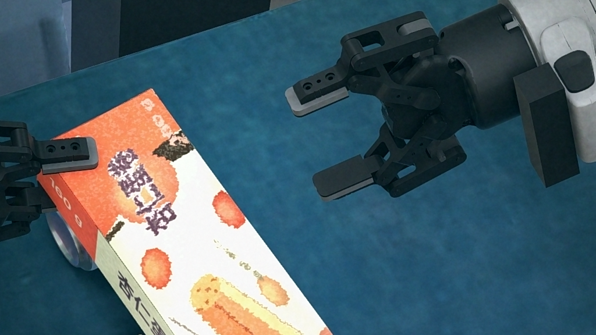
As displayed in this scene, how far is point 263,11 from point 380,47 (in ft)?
1.940

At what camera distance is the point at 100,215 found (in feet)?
5.032

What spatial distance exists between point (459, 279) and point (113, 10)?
1.494ft

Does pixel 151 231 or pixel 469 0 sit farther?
pixel 469 0

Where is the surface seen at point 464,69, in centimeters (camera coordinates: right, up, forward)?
(11.0, 6.5, 156.1)

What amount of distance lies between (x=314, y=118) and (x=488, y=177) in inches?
5.58

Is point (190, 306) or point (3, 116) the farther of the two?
point (3, 116)

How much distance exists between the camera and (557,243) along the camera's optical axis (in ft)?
5.895

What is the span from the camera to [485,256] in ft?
5.858

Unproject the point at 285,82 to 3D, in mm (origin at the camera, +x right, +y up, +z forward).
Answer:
(-10, 66, 1850)

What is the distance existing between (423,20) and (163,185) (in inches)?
7.93

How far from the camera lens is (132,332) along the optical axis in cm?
172.6

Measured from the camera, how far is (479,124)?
157.6 centimetres

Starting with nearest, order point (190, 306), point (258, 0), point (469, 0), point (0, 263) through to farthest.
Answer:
point (190, 306) < point (0, 263) < point (469, 0) < point (258, 0)

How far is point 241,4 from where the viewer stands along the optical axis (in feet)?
6.829

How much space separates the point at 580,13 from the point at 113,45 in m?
0.645

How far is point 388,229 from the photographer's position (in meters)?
1.790

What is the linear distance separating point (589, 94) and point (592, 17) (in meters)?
0.062

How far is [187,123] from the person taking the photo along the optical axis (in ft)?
5.981

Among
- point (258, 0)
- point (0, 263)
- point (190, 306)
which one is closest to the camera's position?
point (190, 306)

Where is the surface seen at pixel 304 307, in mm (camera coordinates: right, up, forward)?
(4, -90, 1515)

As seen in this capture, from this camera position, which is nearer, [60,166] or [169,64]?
[60,166]

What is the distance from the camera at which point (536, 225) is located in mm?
1803
